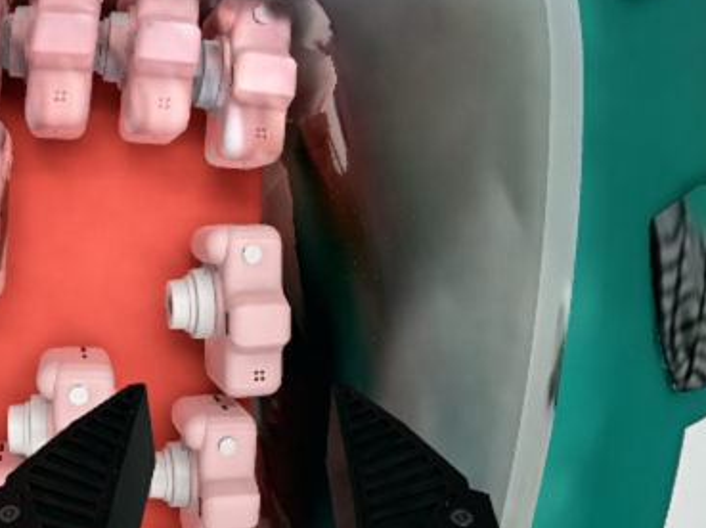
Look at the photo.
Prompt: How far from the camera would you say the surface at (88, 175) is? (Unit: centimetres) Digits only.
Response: 28.2

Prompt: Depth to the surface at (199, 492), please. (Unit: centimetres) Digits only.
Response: 26.7

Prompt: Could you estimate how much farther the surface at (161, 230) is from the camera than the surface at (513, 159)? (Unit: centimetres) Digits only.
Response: 9.9

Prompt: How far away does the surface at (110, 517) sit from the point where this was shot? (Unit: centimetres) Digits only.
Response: 10.5

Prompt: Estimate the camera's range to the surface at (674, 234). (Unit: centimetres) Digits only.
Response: 31.6

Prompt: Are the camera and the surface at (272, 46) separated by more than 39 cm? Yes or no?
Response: no

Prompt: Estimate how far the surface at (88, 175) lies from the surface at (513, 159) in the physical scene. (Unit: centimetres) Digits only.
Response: 20.3

